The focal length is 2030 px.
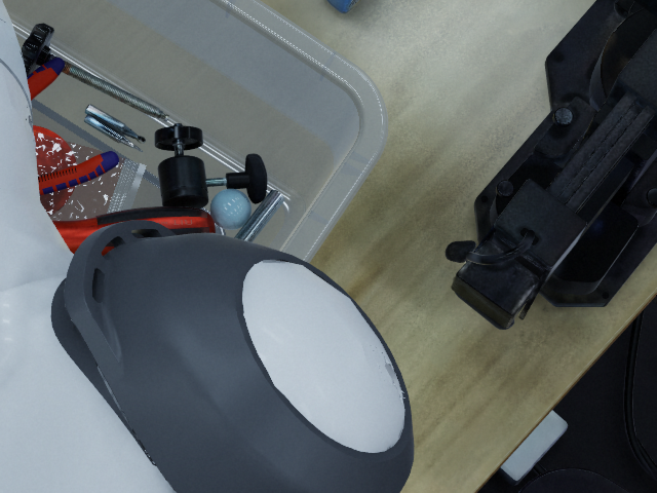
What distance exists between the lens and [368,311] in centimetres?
121.9

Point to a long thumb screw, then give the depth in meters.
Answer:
(140, 105), 1.236 meters

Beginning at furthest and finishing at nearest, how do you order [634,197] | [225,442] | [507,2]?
[507,2], [634,197], [225,442]

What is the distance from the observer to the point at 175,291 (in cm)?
58.1

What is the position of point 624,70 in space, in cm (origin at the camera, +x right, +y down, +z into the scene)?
(16.5, -9.8, 112.9)

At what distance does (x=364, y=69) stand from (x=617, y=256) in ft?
0.657

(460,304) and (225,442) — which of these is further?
(460,304)

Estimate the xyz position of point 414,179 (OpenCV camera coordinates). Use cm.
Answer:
(5.3, -4.1, 125.1)

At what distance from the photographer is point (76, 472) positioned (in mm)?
584

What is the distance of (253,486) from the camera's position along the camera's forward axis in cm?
56.7

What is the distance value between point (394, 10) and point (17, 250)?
2.323 feet

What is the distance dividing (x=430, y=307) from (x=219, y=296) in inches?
25.57

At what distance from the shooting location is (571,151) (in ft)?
4.024

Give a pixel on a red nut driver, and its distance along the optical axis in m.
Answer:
(274, 195), 1.216 m

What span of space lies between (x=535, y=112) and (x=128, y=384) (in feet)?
2.409

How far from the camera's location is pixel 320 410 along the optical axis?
57.6 cm

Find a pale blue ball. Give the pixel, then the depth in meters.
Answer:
(228,214), 1.206 meters

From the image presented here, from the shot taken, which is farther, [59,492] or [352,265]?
[352,265]

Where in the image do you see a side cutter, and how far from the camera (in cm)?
[94,165], 120.0 cm

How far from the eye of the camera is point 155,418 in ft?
1.868

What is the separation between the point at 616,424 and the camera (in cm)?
203.3
